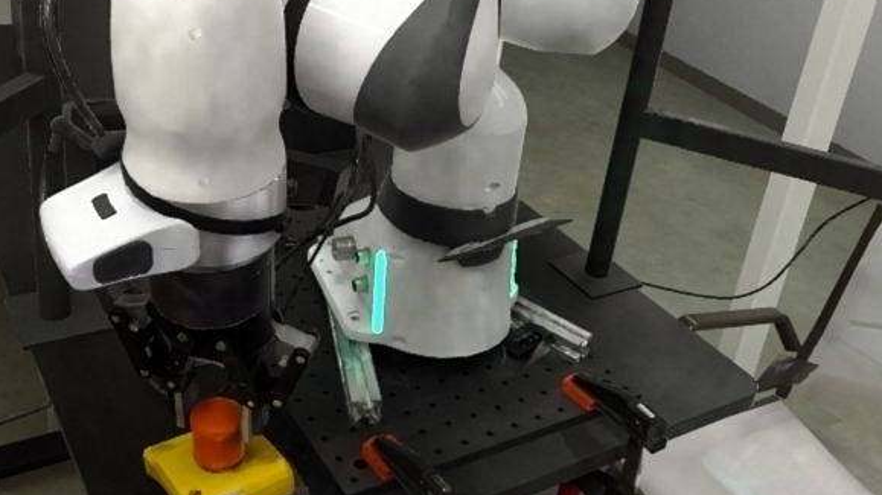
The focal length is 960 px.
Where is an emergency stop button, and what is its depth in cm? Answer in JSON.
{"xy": [220, 430], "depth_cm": 64.2}
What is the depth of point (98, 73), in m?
1.177
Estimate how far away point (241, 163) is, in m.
0.505
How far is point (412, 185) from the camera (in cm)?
80.3
